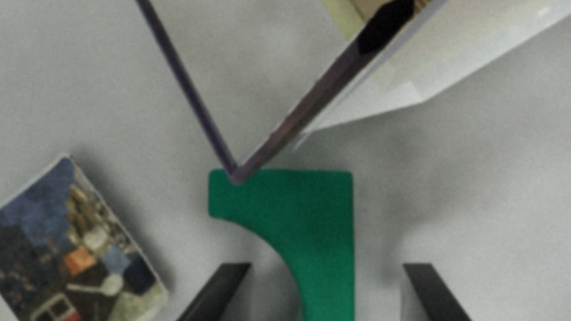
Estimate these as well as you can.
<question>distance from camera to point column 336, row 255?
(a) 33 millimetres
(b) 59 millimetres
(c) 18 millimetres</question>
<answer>b</answer>
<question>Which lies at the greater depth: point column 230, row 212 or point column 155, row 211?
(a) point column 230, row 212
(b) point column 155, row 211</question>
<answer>b</answer>
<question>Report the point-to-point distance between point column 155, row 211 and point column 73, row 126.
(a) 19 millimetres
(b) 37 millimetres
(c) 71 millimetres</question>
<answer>b</answer>
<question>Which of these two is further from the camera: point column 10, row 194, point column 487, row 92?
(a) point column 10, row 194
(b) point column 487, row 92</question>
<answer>a</answer>
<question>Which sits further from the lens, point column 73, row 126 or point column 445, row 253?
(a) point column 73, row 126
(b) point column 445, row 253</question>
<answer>a</answer>
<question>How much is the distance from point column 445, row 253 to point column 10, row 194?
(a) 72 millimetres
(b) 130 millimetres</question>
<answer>b</answer>
